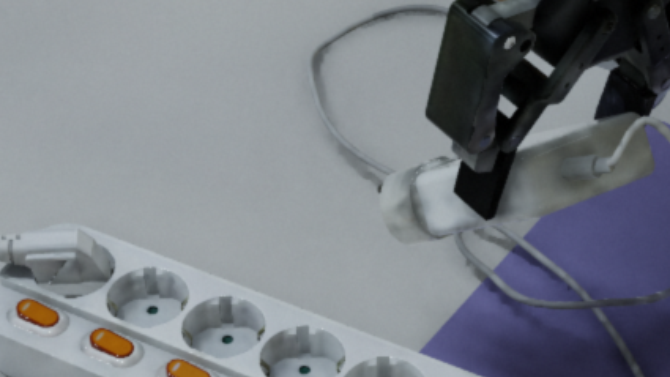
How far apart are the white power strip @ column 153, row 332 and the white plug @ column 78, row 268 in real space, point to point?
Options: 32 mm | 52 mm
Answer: 52 mm
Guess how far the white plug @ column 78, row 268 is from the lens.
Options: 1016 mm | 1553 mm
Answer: 1016 mm
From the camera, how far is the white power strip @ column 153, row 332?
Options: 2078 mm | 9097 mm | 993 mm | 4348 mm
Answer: 993 mm
